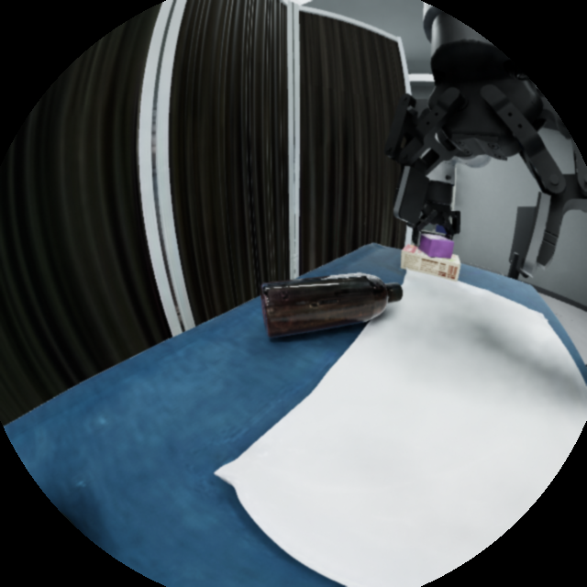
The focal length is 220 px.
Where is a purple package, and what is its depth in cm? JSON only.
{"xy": [427, 241], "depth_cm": 44.1}
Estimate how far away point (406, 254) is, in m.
0.472
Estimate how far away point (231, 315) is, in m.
0.305
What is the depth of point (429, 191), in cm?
39.5
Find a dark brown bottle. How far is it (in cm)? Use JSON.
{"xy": [302, 309], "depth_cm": 23.4}
